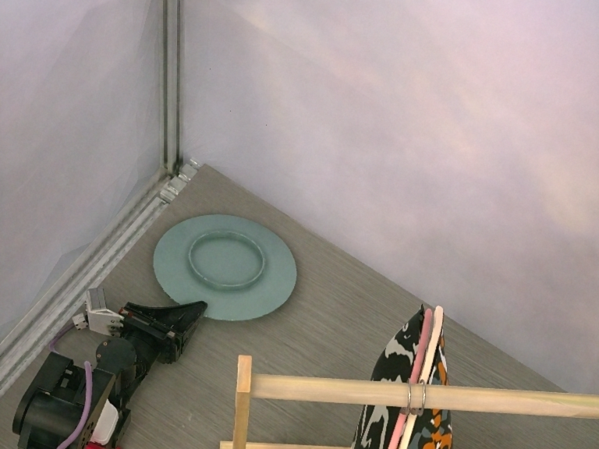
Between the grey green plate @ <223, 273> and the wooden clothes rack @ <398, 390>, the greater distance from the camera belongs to the grey green plate.
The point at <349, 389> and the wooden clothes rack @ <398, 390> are 6 centimeters apart.
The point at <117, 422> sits 255 centimeters from the camera.
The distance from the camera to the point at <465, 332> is 277 centimeters.
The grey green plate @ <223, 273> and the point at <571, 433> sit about 57 centimeters from each other.
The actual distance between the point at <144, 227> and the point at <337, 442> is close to 47 centimeters.
